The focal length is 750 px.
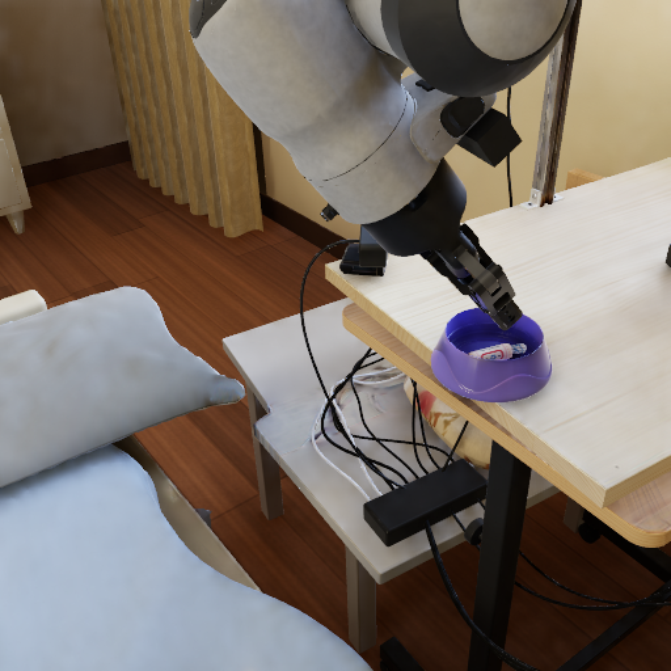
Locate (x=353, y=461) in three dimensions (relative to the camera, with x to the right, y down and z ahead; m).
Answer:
(0.023, 0.168, 1.000)

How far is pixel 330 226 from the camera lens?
230.2 centimetres

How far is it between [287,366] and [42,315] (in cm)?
37.4

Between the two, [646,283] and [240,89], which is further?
[646,283]

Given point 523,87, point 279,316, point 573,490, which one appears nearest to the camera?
point 573,490

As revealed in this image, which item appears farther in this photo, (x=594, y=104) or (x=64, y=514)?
(x=594, y=104)

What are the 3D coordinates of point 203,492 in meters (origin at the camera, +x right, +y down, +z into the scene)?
(-0.265, 0.315, 1.517)

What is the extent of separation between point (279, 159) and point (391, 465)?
1.609m

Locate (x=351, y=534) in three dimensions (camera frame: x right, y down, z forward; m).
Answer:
(0.020, 0.237, 0.897)

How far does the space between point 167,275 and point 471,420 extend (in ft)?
5.762

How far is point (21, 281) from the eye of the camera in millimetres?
2274

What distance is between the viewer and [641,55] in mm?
1303

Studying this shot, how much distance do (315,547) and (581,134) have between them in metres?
0.937

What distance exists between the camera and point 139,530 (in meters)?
0.850

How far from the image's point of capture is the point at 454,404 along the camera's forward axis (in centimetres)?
66.2

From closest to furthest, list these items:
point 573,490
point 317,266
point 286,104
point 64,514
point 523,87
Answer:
point 286,104, point 573,490, point 64,514, point 523,87, point 317,266

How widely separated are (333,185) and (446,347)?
8.18 inches

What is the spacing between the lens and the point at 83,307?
111.5 cm

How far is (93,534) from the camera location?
0.845m

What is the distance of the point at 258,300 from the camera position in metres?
2.131

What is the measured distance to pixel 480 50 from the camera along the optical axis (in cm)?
36.9

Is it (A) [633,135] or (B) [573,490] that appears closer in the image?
(B) [573,490]

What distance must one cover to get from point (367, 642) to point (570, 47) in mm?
911
